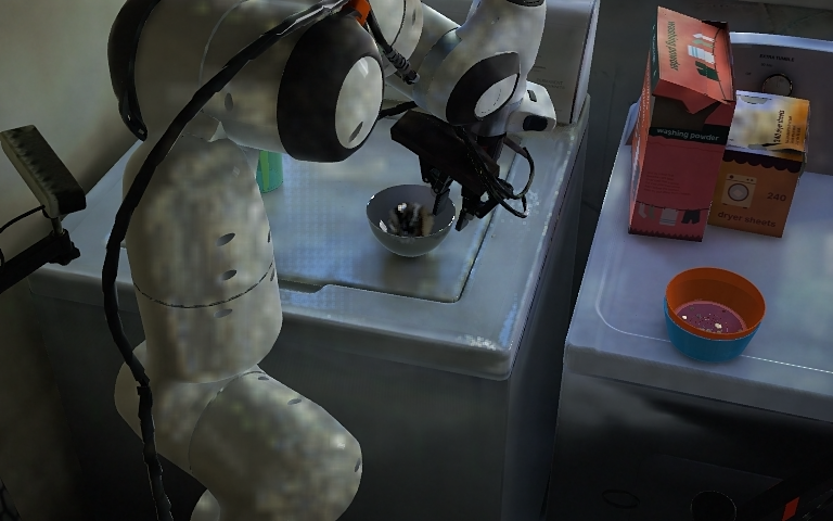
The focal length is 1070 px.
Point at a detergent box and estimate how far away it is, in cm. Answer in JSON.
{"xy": [687, 134], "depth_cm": 140.7}
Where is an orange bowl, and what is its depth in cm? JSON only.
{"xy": [743, 296], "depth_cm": 133.9}
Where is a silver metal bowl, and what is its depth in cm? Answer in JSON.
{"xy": [404, 226], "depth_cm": 151.1}
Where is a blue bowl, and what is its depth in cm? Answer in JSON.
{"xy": [694, 350], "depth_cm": 129.4}
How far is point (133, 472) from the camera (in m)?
1.686
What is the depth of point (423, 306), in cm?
139.4
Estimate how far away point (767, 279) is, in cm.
143.7
